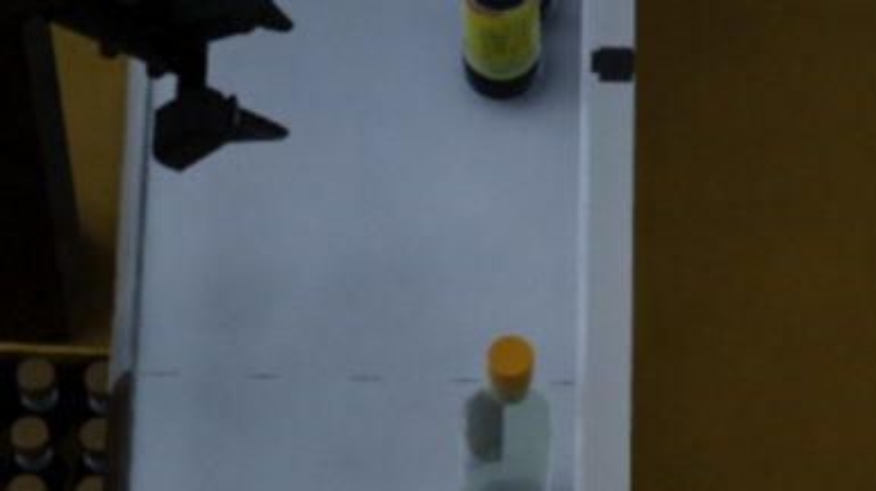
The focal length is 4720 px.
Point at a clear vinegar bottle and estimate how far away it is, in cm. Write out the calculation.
Location: (499, 433)
Edge pixels: (459, 464), (550, 464)
Size in the image = 550 - 459 = 91 px
Physical size ≈ 6.7 cm
Depth = focal length · physical size / size in the image = 4720 · 6.7 / 91 = 347.5 cm
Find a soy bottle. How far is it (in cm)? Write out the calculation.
Location: (508, 73)
Edge pixels: (462, 50), (540, 50)
Size in the image = 540 - 462 = 78 px
Physical size ≈ 6.2 cm
Depth = focal length · physical size / size in the image = 4720 · 6.2 / 78 = 375.2 cm
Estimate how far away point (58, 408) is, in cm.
468.7
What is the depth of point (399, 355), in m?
3.635
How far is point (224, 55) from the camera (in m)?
3.752
